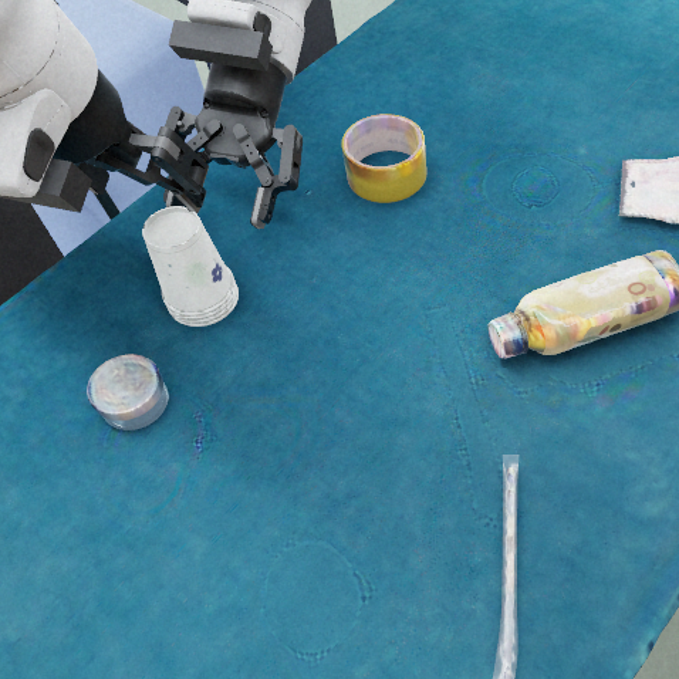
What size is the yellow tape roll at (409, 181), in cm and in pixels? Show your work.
Actual size: about 10.1 cm
Edge pixels: (378, 115), (392, 201)
Size in pixels = sqrt((392 - 378)^2 + (201 - 115)^2) = 87 px
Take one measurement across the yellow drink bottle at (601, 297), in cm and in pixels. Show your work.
Actual size: about 6.3 cm
Edge pixels: (592, 270), (613, 333)
Size in pixels = sqrt((613 - 592)^2 + (333 - 270)^2) = 66 px
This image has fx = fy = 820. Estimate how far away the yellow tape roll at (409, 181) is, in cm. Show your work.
Distance = focal length * actual size / size in pixels = 820 * 10.1 / 87 = 95.2 cm
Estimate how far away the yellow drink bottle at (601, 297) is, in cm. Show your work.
Distance = focal length * actual size / size in pixels = 820 * 6.3 / 66 = 78.3 cm
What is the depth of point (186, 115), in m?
0.845
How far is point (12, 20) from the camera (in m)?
0.478
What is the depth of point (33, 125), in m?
0.521
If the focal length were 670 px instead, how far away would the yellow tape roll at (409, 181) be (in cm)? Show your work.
Distance = focal length * actual size / size in pixels = 670 * 10.1 / 87 = 77.8 cm
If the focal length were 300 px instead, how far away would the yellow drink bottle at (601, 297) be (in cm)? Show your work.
Distance = focal length * actual size / size in pixels = 300 * 6.3 / 66 = 28.6 cm
